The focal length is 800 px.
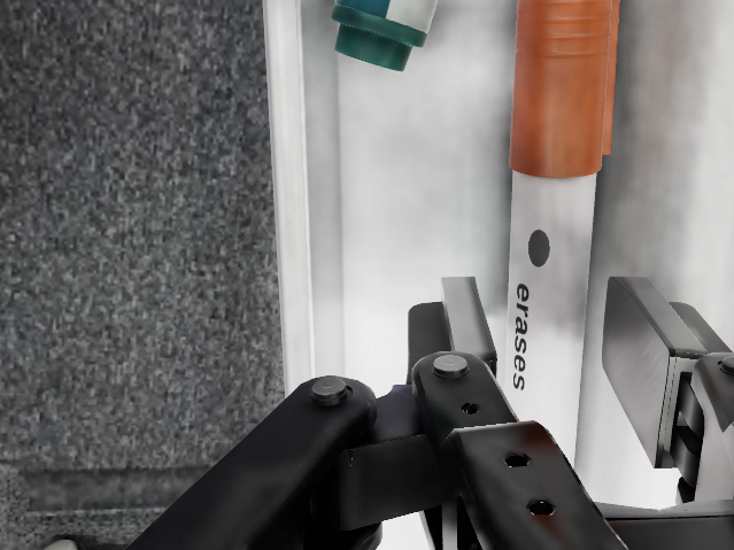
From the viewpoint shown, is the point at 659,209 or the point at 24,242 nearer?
the point at 659,209

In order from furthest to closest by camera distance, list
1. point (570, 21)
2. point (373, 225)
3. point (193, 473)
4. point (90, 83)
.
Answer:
point (193, 473) → point (90, 83) → point (373, 225) → point (570, 21)

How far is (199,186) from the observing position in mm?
932

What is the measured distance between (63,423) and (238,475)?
977mm

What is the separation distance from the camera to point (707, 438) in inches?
4.33

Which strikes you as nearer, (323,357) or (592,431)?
(323,357)

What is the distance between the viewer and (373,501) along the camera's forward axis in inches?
4.57

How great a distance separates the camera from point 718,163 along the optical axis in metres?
0.15

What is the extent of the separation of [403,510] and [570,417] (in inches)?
2.78

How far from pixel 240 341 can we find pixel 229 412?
10.2 cm

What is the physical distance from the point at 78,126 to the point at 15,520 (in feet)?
1.68

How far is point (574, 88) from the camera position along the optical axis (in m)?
0.15

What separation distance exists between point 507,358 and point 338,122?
65 millimetres

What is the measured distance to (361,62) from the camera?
6.12 inches

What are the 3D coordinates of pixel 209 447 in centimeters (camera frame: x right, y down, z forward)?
(-20.6, 22.6, 105.4)

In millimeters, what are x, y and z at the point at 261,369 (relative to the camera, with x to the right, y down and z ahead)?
(-136, 121, 1032)

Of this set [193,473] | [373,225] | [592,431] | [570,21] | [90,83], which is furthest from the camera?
[193,473]

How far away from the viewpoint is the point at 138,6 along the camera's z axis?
0.85m

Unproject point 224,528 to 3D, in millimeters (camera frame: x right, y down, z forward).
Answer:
(-16, 28, 90)

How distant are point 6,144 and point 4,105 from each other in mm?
41

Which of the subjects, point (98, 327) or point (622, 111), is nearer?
point (622, 111)

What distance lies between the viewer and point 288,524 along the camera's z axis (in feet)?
0.32

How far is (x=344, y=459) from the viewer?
11.2 cm
